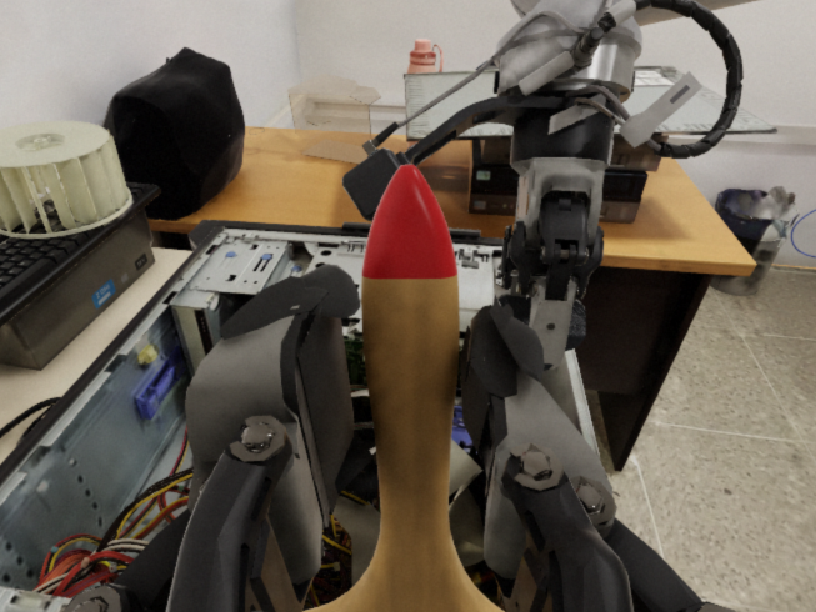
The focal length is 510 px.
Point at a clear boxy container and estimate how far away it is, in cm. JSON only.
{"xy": [321, 108], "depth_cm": 124.2}
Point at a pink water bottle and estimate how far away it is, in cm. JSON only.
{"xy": [417, 61], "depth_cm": 122.3}
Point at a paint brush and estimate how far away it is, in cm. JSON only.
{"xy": [404, 360], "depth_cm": 12.3}
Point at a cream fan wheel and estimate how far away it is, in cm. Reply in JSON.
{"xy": [93, 160], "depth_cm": 71.7}
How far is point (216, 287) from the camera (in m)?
0.565
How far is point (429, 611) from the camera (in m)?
0.147
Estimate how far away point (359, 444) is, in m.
0.131
